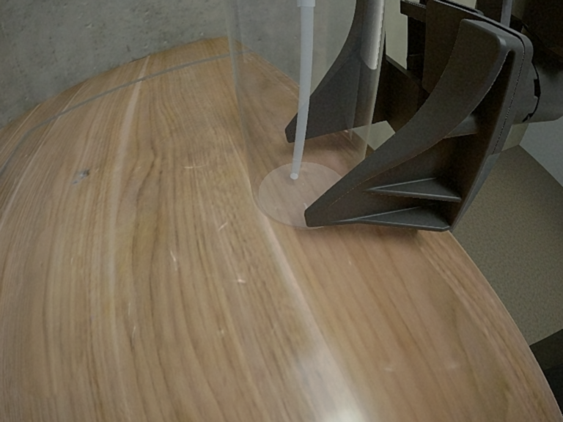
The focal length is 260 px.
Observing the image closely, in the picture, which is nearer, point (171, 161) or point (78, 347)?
point (78, 347)

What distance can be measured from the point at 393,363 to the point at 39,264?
25.0 cm

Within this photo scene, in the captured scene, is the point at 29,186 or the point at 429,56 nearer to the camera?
the point at 429,56

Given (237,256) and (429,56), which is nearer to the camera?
(429,56)

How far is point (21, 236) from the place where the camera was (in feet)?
0.527

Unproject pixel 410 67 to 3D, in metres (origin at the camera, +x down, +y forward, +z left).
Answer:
(-0.088, 0.131, -0.079)

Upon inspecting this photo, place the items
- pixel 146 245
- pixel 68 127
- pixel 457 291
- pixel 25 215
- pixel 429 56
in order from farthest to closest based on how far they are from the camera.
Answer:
pixel 68 127
pixel 25 215
pixel 146 245
pixel 457 291
pixel 429 56

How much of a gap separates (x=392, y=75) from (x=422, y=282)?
0.133 m

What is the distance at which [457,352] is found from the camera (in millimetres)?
100

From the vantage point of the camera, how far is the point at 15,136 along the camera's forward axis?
33.4 cm

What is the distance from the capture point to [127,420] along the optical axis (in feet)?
0.274

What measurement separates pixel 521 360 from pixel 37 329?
303mm

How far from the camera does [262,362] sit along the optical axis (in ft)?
0.354

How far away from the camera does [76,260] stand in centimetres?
14.6

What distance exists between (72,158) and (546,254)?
2.046 m

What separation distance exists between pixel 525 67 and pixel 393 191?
7.8 centimetres

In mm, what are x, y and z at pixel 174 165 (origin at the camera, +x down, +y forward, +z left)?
(-38, 205, 89)

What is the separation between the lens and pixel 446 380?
0.092 meters

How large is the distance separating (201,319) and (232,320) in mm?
17

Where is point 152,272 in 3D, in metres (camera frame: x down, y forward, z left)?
(0.037, 0.141, 0.077)

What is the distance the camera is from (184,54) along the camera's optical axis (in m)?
0.468

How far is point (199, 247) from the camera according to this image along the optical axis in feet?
0.497

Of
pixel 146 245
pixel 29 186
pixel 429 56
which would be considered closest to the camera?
pixel 429 56
